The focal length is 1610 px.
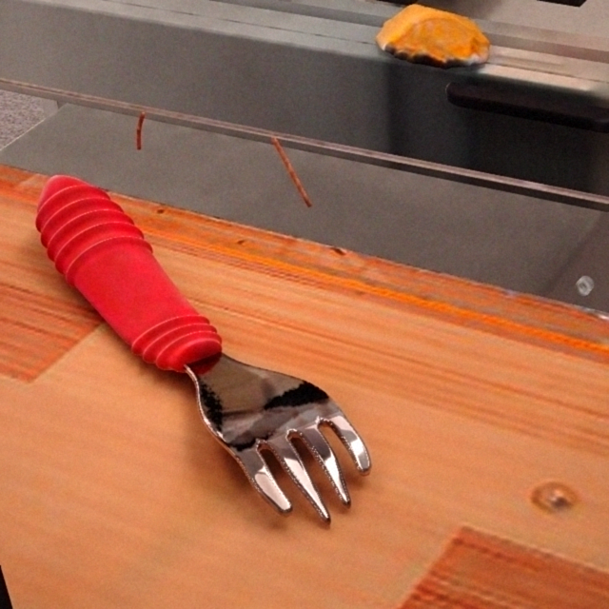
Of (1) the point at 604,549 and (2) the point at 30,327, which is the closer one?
(1) the point at 604,549

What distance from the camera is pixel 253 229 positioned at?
0.416 m

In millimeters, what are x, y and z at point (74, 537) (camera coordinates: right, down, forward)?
(-46, 46, 321)

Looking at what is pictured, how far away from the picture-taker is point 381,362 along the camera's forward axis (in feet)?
1.190

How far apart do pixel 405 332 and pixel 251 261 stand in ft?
0.168

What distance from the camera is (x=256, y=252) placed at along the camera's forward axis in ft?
1.334

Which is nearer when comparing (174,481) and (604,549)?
(604,549)

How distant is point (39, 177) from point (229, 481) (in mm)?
150

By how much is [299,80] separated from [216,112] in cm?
3.9

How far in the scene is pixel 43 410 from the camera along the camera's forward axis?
0.357 meters

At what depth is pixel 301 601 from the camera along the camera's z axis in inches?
11.83

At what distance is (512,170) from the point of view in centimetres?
50.4

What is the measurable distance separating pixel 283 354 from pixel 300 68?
0.593 feet

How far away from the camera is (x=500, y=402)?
1.138 feet

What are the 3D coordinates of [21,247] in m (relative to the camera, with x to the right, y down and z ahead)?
(-0.074, -0.015, 0.417)

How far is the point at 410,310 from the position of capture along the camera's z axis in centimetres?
37.9

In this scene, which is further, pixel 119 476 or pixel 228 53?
pixel 228 53
